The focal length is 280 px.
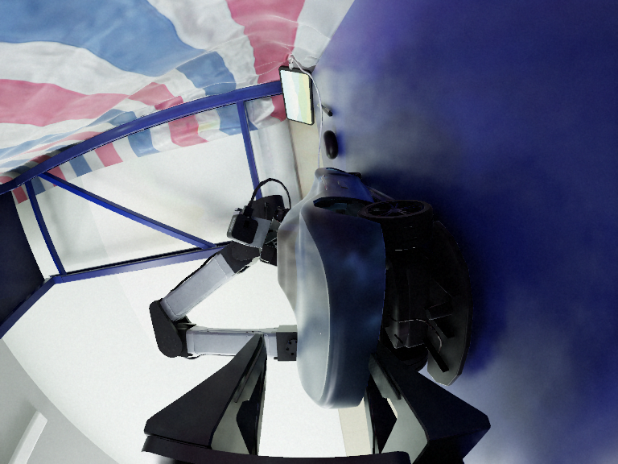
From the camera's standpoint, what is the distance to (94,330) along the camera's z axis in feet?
3.05

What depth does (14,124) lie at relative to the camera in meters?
0.18

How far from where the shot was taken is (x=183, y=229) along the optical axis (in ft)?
2.64

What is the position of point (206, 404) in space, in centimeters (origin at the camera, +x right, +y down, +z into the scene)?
(-3.1, 5.2, 7.0)

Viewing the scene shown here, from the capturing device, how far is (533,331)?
73 millimetres

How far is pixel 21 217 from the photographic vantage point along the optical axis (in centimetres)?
71.3

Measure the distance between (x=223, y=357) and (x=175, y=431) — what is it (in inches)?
43.06

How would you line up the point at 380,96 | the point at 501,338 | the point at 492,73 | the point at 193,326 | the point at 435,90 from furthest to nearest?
the point at 193,326, the point at 380,96, the point at 435,90, the point at 501,338, the point at 492,73

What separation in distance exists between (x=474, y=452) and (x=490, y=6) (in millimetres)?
209

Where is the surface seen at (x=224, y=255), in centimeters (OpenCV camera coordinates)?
(-16.8, 4.7, 54.3)

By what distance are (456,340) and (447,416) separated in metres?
0.06

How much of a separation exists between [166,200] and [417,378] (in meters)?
0.84

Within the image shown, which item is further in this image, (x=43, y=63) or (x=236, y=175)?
(x=236, y=175)

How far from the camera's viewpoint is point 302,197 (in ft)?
2.61

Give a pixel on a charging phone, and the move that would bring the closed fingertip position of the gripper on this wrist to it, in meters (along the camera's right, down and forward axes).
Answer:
[297,105], offset (-0.030, -0.348, 0.472)

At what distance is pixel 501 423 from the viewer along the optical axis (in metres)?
0.09

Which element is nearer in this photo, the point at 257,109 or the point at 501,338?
the point at 501,338

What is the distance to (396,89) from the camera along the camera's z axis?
0.517 feet
